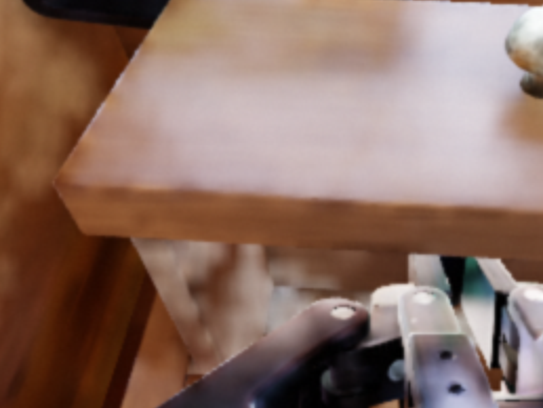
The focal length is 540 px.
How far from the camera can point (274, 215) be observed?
0.365ft

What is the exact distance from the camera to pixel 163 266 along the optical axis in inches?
5.68

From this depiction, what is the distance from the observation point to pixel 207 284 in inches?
6.53

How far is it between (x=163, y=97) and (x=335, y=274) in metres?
0.138

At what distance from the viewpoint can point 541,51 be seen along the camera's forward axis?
0.105 m

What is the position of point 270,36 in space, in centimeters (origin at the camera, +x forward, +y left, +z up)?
(14.5, -0.1, 4.4)

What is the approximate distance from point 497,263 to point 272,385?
0.075 metres

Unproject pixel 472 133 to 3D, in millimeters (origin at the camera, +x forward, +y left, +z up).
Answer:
(112, -44, 15)

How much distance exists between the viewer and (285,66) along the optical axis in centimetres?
13.6

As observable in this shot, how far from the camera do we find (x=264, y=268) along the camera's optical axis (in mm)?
239

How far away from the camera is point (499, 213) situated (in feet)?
0.322

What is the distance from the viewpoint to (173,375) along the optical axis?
0.188 meters

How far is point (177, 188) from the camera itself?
11.2cm

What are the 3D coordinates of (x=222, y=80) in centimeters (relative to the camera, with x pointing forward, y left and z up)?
(13.4, 1.0, 2.9)
